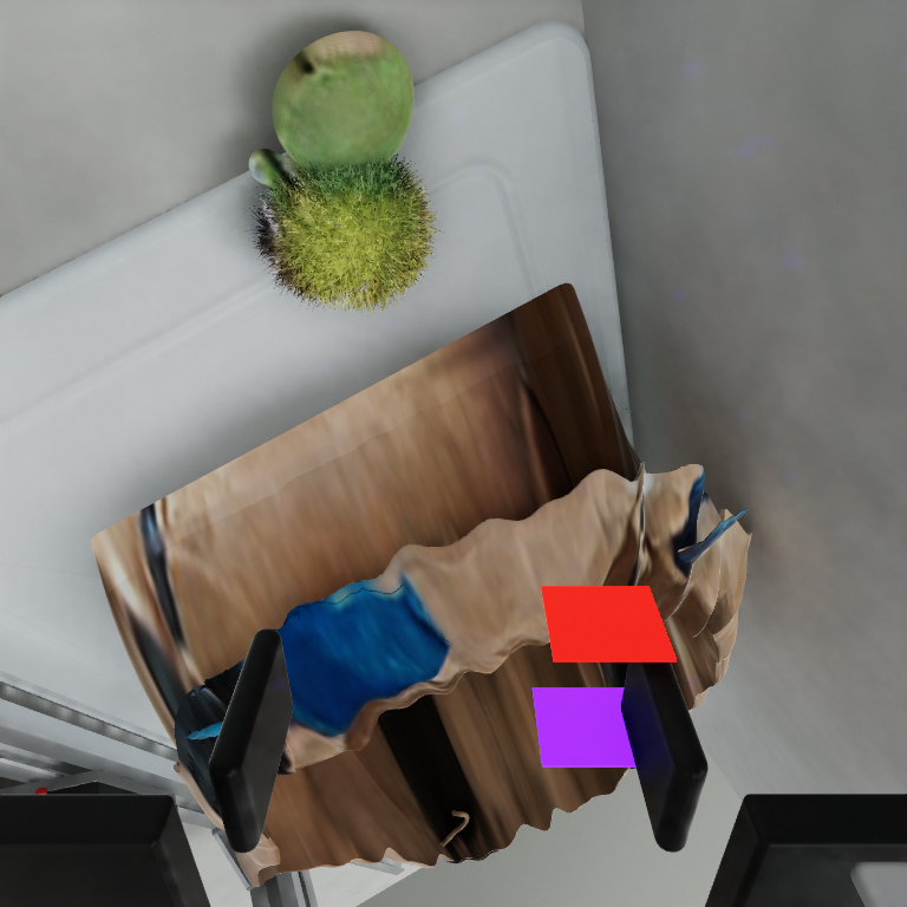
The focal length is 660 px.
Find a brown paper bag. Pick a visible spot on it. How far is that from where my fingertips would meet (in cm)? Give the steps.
Where the fingertips would meet: pixel (457, 666), depth ~ 11.1 cm
Brown paper bag: pixel (364, 417), depth ~ 25.3 cm
Ahead = object depth - fingertip depth = 25.3 - 11.1 = 14.2 cm
Right of the fingertips ~ -3.5 cm
Down from the fingertips ~ -5.0 cm
Distance = sqrt(ahead**2 + right**2 + down**2) = sqrt(14.2**2 + (-3.5)**2 + (-5.0)**2) = 15.5 cm
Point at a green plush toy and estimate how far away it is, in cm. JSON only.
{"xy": [350, 99], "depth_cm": 16.1}
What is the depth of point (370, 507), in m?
0.234
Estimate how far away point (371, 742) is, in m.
0.384
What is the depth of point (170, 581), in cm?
23.4
